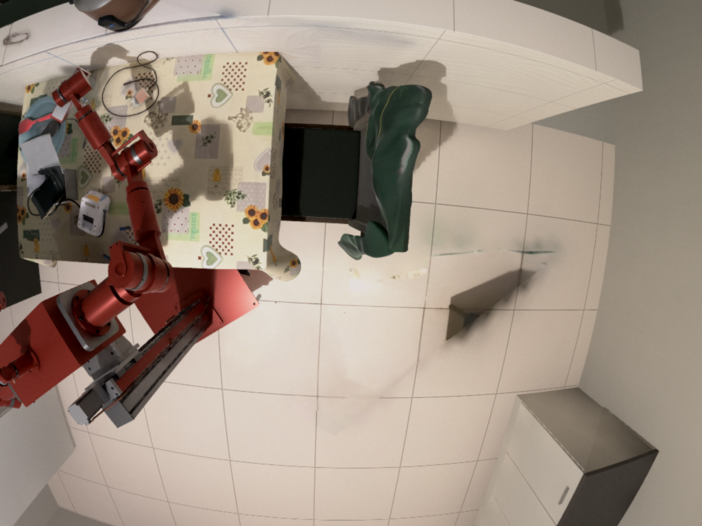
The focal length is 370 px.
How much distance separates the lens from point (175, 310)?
5.223ft

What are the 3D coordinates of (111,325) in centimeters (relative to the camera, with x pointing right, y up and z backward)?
(-57.7, -15.1, -74.1)

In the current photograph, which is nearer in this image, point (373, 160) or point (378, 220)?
point (373, 160)

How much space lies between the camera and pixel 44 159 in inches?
33.46

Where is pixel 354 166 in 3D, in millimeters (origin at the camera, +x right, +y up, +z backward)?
(14, 364, -1350)

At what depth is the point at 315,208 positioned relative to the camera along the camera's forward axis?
136.9cm

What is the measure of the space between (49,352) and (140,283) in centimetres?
31.2

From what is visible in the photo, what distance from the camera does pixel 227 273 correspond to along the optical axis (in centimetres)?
157.8

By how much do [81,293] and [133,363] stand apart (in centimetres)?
31.8

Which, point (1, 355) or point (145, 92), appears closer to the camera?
point (1, 355)

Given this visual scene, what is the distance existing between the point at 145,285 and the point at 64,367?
298mm

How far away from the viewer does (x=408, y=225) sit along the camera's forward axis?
925mm

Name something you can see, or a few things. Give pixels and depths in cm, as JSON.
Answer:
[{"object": "brown kitchen appliance", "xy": [117, 17], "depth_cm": 61.7}, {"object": "grey box", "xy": [33, 152], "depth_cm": 82.4}, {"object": "white blood pressure monitor", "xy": [92, 201], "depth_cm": 94.1}, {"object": "black arm cuff", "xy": [55, 183], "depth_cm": 88.9}, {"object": "green jacket", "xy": [395, 170], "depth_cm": 85.0}]

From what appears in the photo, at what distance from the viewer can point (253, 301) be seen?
1609mm

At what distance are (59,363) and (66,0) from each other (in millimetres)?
1470

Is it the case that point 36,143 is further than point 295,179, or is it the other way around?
point 295,179

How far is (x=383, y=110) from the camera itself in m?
0.871

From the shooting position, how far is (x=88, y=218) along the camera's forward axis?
96.2 cm
